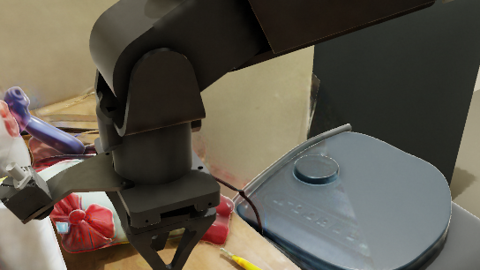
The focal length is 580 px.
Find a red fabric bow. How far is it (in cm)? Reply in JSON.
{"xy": [80, 233], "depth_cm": 55.2}
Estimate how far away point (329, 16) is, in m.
0.342
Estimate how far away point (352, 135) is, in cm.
92.4
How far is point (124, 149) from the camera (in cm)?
38.6
